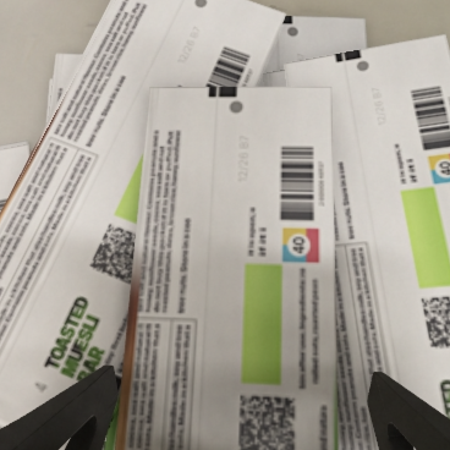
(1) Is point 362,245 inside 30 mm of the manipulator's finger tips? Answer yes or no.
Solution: No.
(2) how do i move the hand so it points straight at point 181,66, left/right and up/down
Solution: 29 mm left and 106 mm up.
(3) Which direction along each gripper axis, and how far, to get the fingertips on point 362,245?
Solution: 51 mm right, 32 mm up and 45 mm forward.
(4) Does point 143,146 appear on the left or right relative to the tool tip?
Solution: Left.
